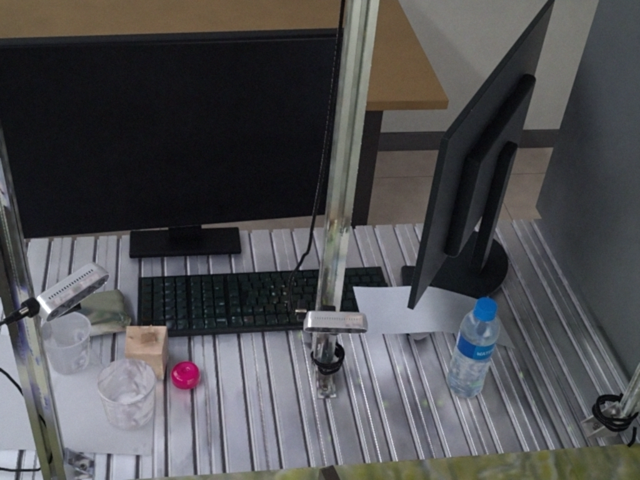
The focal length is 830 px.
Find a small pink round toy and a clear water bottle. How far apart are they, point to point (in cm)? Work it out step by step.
Small pink round toy: at (182, 377), depth ≈ 125.7 cm
Clear water bottle: at (475, 367), depth ≈ 124.2 cm
Difference across the image ≈ 44.1 cm
Depth difference = 125.7 − 124.2 = 1.5 cm
Straight-line distance = √(difference across the image² + depth difference²) = √(44.1² + 1.5²) = 44.1 cm
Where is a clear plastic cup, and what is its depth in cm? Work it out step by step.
Position in the image: (122, 404)
Edge pixels: (118, 360), (142, 425)
Span in the image = √((142 − 118)² + (425 − 360)²) = 69 px
Real span ≈ 10.1 cm
Distance = focal length × real span ÷ span in the image = 830 × 10.1 ÷ 69 = 121.5 cm
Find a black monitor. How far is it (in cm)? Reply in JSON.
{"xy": [471, 156], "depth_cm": 121.7}
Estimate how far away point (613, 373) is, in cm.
136.7
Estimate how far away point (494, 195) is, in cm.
138.6
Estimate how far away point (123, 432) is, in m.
1.195
